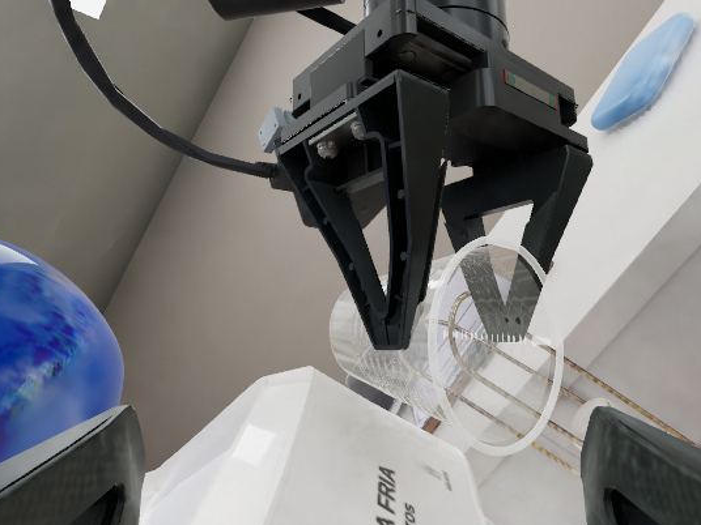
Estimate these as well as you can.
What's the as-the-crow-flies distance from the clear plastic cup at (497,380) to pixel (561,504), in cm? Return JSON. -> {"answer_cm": 35.0}
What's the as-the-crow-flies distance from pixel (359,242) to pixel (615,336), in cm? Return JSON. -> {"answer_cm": 33.1}
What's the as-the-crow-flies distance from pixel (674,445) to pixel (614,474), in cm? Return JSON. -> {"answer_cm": 1.0}
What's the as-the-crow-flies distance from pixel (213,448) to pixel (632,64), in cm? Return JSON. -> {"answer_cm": 63.8}
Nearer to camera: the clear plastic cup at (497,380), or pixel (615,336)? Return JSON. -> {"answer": "clear plastic cup at (497,380)"}
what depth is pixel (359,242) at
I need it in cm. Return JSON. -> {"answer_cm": 16.4}
